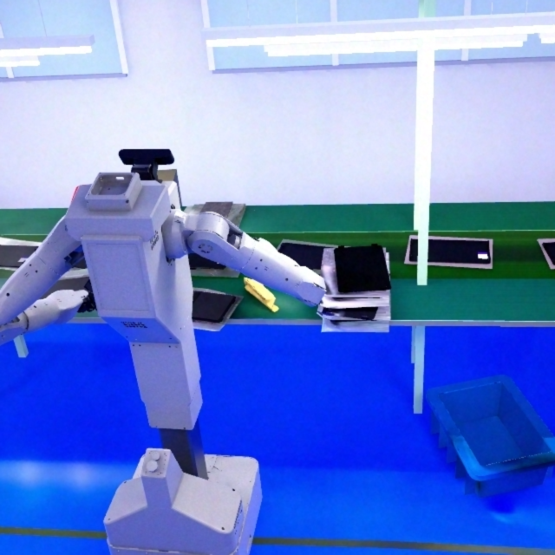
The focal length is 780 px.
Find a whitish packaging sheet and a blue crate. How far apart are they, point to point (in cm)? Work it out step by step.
Whitish packaging sheet: at (340, 328), depth ≈ 303.2 cm
Blue crate: at (497, 431), depth ≈ 353.6 cm
Gap across the image ≈ 90.9 cm
Depth gap = 353.6 − 303.2 = 50.4 cm
Total distance = √(gap across the image² + depth gap²) = √(90.9² + 50.4²) = 103.9 cm
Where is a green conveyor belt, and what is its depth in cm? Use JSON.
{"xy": [530, 261], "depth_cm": 335.5}
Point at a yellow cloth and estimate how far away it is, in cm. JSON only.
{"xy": [253, 286], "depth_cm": 322.0}
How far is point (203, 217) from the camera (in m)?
2.399
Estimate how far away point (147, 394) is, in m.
2.729
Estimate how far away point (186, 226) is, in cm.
238.3
